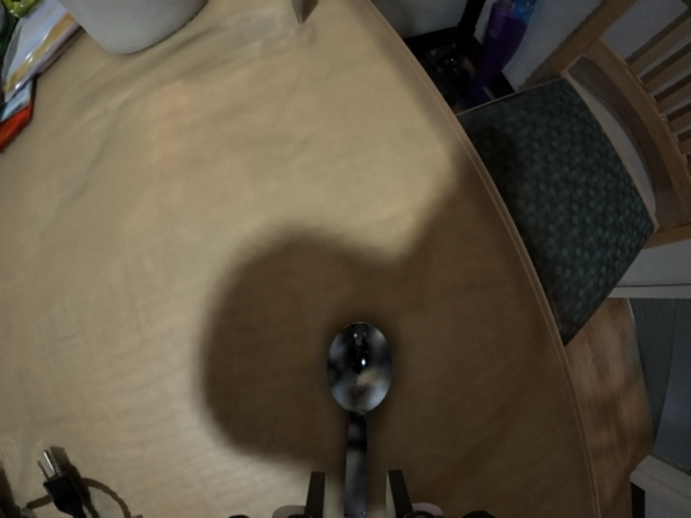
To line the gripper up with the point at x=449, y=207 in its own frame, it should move 0.05 m to the right and 0.14 m up.
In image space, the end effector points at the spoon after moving up.
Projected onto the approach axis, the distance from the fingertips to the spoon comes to 0.02 m.
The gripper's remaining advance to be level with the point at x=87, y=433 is 0.02 m.
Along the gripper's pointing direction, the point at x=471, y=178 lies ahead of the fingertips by 0.02 m.
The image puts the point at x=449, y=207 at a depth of 0.17 m.
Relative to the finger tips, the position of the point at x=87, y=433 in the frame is higher.
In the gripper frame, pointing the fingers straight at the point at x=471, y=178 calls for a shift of 0.06 m to the right and 0.15 m up.
